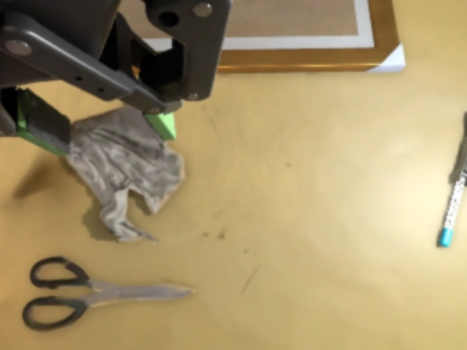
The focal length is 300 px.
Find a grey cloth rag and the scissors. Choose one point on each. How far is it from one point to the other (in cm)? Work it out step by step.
Grey cloth rag: pixel (124, 152), depth: about 36.5 cm
Scissors: pixel (179, 292), depth: about 32.8 cm
Offset in the image plane: about 17.1 cm
Depth offset = 36.5 - 32.8 = 3.7 cm
Distance = sqrt(offset in the image plane^2 + depth offset^2) = sqrt(17.1^2 + 3.7^2) = 17.5 cm
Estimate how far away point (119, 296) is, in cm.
32.6
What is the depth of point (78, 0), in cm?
7.6
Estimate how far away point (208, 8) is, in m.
0.08
